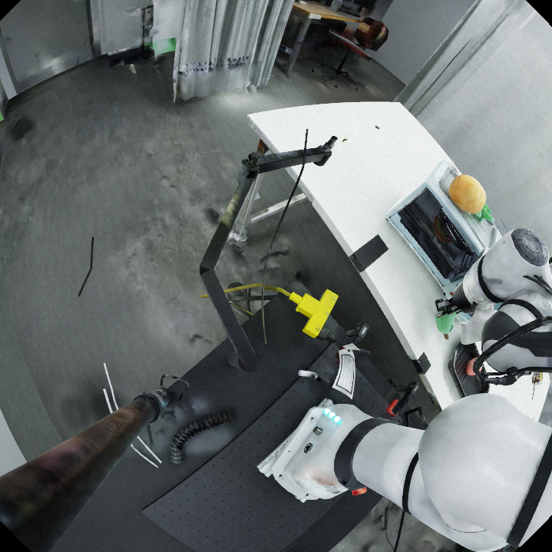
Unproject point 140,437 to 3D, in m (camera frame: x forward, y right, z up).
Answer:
(0.386, -0.266, -0.321)

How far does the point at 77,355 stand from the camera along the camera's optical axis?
37.42 inches

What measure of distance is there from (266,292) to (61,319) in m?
1.112

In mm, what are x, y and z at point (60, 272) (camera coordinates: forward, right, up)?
(1030, -1161, 10)

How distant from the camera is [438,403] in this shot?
53.8cm

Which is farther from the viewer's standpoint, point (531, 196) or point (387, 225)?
point (531, 196)

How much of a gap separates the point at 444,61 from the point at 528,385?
1.696 metres

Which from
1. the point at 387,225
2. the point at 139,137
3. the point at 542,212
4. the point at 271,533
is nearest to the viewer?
the point at 271,533

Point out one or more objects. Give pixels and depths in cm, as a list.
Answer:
- ribbed hose (193, 428): 40.6 cm
- light blue oven (425, 205): 51.2 cm
- toy pineapple (468, 186): 41.9 cm

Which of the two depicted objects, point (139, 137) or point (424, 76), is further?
point (139, 137)

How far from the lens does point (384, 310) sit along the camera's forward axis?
592mm

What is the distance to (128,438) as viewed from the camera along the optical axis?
0.157m

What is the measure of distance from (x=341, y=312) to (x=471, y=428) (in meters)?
1.290

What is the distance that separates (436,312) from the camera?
0.485 metres

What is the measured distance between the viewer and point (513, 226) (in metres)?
0.990

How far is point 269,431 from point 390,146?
97.9 centimetres

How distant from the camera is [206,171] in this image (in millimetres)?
1447

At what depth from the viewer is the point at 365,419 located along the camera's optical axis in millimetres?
368
